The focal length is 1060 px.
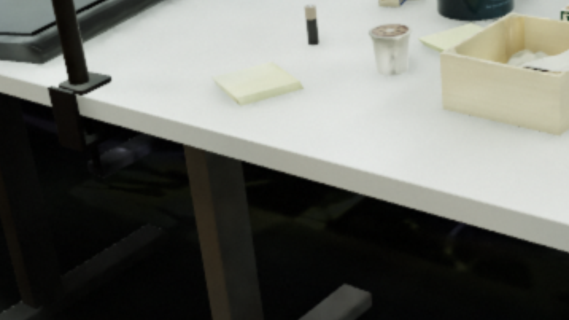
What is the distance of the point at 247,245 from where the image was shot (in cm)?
180.1

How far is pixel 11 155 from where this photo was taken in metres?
2.07

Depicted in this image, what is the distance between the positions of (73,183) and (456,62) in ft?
6.25

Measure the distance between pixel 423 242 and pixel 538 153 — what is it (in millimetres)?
1384

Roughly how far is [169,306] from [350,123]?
1235 mm

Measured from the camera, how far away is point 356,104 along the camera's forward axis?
1.11 metres

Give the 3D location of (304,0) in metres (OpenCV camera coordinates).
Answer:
(0.027, -0.218, 1.453)

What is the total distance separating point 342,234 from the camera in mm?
2407

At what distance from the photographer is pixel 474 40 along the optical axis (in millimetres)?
1086

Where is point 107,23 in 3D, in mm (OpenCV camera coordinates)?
(-239, -184, 1419)

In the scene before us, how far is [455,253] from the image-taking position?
2.28m

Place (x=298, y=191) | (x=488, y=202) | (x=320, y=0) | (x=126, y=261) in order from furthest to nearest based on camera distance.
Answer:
(x=298, y=191)
(x=126, y=261)
(x=320, y=0)
(x=488, y=202)

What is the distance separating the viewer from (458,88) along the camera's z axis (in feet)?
3.46

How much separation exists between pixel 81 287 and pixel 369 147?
1.39 metres

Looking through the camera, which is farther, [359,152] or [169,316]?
[169,316]

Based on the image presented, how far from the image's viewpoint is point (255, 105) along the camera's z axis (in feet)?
3.75
